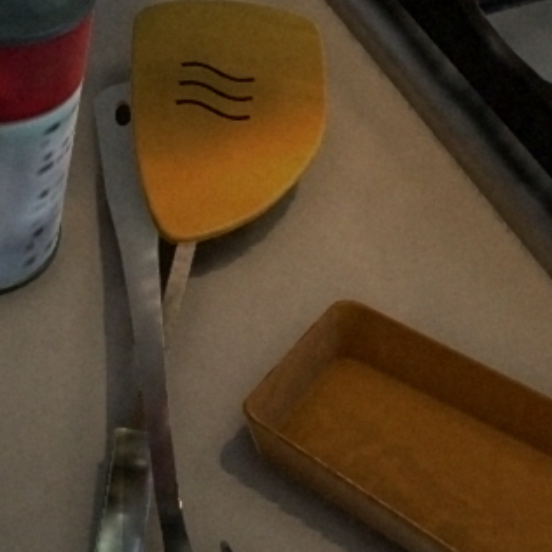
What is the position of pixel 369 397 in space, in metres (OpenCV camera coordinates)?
(0.031, 0.040, 1.402)

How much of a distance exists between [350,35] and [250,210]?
5.52 inches

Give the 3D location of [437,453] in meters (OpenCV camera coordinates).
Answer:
(0.053, 0.058, 1.386)

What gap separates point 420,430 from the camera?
139.3 centimetres

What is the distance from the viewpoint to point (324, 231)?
4.820 ft

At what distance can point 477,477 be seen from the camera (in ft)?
4.53

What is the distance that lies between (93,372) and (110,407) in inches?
0.68

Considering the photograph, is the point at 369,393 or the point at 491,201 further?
the point at 491,201

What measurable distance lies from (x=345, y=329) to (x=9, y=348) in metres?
0.11

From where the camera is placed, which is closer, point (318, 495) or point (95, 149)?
point (318, 495)

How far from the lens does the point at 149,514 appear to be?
1348 mm

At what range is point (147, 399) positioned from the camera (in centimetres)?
135.0

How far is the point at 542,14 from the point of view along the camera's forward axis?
1643 mm

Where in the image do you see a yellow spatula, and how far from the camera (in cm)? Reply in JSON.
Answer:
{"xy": [264, 130], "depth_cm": 146.9}

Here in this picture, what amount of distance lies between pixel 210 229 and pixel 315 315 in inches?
1.82

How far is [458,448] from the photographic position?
139.0cm

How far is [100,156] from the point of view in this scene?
1.48 m

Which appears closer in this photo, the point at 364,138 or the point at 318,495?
the point at 318,495
